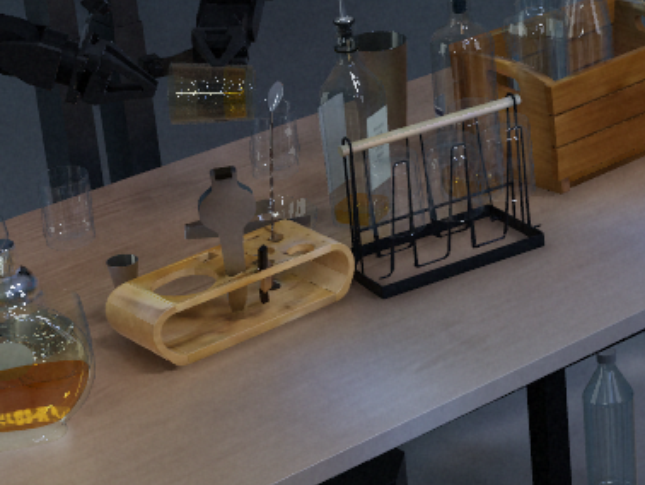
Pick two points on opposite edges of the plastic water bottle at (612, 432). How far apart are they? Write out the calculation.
Real size ≈ 8.2 cm
Edges: (585, 434), (636, 432)
Size in pixels = sqrt((636 - 585)^2 + (434 - 432)^2) = 51 px
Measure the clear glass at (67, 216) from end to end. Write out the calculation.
Real size ≈ 10.9 cm
Edges: (61, 166), (71, 249)
Size in pixels = sqrt((71 - 61)^2 + (249 - 166)^2) = 84 px
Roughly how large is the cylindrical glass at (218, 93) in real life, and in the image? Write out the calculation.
Real size ≈ 11.5 cm
Edges: (167, 93), (257, 93)
Size in pixels = 257 - 167 = 90 px
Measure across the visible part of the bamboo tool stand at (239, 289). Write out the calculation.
Real size ≈ 28.4 cm
Edges: (124, 336), (347, 246)
Size in pixels = sqrt((347 - 124)^2 + (336 - 246)^2) = 240 px
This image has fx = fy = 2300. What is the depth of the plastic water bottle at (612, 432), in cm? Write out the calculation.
Distance = focal length * real size / size in pixels = 2300 * 8.2 / 51 = 369.8 cm
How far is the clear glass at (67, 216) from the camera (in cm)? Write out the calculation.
Distance = focal length * real size / size in pixels = 2300 * 10.9 / 84 = 298.5 cm
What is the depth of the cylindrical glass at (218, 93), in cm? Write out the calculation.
Distance = focal length * real size / size in pixels = 2300 * 11.5 / 90 = 293.9 cm
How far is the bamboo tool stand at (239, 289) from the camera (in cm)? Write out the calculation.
Distance = focal length * real size / size in pixels = 2300 * 28.4 / 240 = 272.2 cm
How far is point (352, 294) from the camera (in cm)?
272.6
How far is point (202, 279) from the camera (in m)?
2.789
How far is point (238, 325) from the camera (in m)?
2.639
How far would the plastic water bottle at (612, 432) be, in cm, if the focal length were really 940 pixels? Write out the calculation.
Distance = focal length * real size / size in pixels = 940 * 8.2 / 51 = 151.1 cm
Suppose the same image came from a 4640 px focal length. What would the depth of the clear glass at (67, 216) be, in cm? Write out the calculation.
Distance = focal length * real size / size in pixels = 4640 * 10.9 / 84 = 602.1 cm
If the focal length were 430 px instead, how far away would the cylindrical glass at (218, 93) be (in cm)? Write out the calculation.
Distance = focal length * real size / size in pixels = 430 * 11.5 / 90 = 54.9 cm
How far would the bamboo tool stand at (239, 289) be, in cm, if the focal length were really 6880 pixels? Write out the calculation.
Distance = focal length * real size / size in pixels = 6880 * 28.4 / 240 = 814.1 cm
